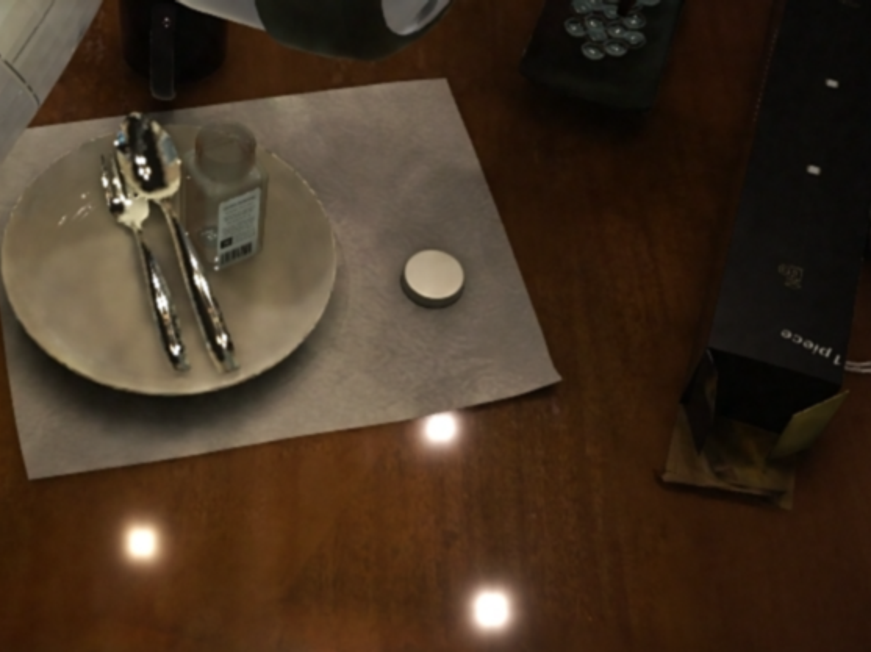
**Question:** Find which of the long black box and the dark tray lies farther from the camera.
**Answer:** the dark tray

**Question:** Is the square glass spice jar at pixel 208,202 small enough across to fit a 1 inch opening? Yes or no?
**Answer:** no

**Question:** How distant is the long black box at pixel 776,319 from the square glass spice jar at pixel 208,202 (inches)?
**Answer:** 14.2 inches

